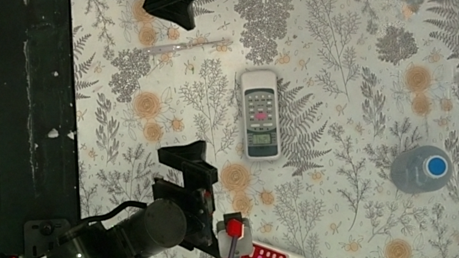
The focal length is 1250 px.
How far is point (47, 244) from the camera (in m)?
1.859
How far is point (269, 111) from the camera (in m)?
1.873
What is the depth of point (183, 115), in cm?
189.1
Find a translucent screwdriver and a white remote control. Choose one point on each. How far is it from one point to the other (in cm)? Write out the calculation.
Translucent screwdriver: pixel (161, 51), depth ≈ 189.4 cm
White remote control: pixel (268, 143), depth ≈ 186.5 cm
Offset in the image plane ≈ 21.1 cm
Depth offset = 189.4 - 186.5 = 2.9 cm
Distance = √(offset in the image plane² + depth offset²) = √(21.1² + 2.9²) = 21.3 cm
